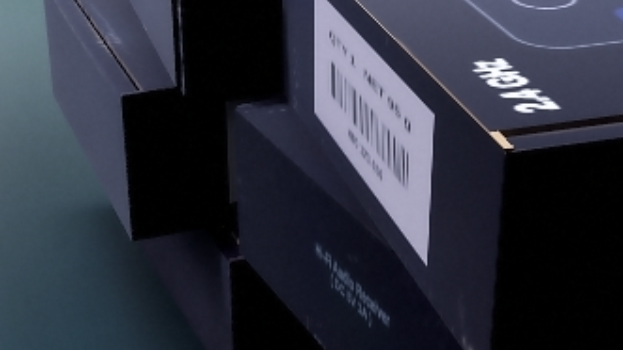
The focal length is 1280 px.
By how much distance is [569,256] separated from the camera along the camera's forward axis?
0.17 meters

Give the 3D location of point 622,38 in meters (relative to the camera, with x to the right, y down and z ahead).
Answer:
(0.046, -0.020, 0.196)

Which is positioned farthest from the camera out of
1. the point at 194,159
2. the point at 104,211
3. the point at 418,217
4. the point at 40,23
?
the point at 40,23

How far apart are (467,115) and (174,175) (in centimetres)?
12.1

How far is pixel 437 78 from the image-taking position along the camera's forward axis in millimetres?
183

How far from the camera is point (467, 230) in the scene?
17.9 cm

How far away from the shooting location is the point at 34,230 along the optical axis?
1.196 ft

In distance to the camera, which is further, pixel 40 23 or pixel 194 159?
pixel 40 23

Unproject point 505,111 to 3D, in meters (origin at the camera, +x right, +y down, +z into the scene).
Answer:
(0.025, -0.008, 0.173)

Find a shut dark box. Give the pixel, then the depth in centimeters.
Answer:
(567,47), 19.3 centimeters

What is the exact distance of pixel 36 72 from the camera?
1.552 ft

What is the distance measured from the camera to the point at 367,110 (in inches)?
8.47

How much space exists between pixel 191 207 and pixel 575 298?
0.420ft

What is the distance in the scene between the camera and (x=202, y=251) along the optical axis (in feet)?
0.98

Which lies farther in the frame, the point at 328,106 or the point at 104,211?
the point at 104,211

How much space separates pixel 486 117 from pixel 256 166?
0.09m

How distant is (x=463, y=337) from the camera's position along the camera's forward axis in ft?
0.61

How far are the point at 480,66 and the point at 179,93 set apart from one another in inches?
4.03
